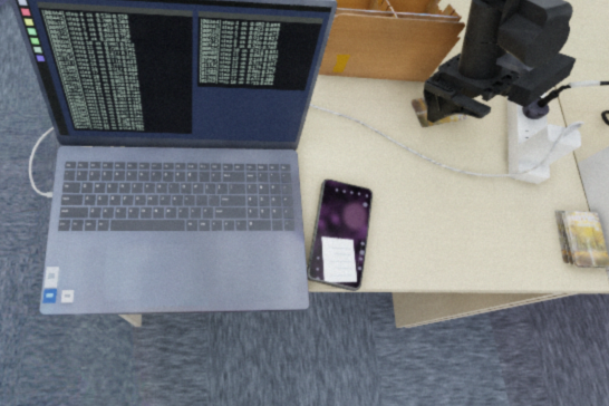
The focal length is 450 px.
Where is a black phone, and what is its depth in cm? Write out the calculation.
Pixel: (332, 223)
Endpoints: (332, 286), (349, 184)
Apparent span = √((349 − 332)² + (286 − 184)²) = 103 px
Actual span ≈ 15.8 cm
Distance = focal length × actual span ÷ apparent span = 450 × 15.8 ÷ 103 = 69.0 cm
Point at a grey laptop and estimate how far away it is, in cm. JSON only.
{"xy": [151, 79], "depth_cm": 57.6}
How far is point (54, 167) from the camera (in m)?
1.435
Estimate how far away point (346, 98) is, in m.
0.749
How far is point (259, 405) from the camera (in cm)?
125.7
